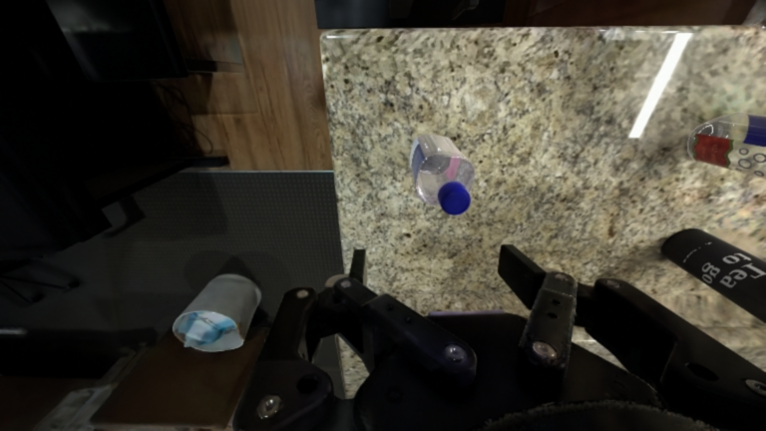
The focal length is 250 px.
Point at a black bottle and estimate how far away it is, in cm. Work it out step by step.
Pixel: (730, 275)
Opposite edges: (711, 287), (737, 247)
Size in the image = sqrt((737 - 711)^2 + (287 - 247)^2) = 48 px
True size ≈ 7.6 cm
Distance from the camera = focal length * true size / size in the image = 250 * 7.6 / 48 = 39.6 cm
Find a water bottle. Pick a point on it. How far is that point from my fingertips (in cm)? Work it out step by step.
Where the fingertips would meet: pixel (428, 252), depth ≈ 17.2 cm
Water bottle: pixel (447, 166), depth ≈ 26.8 cm
Ahead = object depth - fingertip depth = 26.8 - 17.2 = 9.6 cm
Right of the fingertips ≈ 3.8 cm
Down from the fingertips ≈ -7.9 cm
Total distance = sqrt(ahead^2 + right^2 + down^2) = sqrt(9.6^2 + 3.8^2 + (-7.9)^2) = 13.0 cm
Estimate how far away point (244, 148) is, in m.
1.265
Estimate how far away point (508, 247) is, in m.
0.150
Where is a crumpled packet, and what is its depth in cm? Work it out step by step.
Pixel: (193, 335)
Opposite edges: (185, 334), (224, 329)
Size in the image = sqrt((224 - 185)^2 + (334 - 329)^2) = 39 px
True size ≈ 24.1 cm
Distance from the camera = focal length * true size / size in the image = 250 * 24.1 / 39 = 154.5 cm
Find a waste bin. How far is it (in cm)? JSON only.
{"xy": [237, 299], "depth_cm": 151.1}
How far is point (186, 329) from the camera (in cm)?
149.5
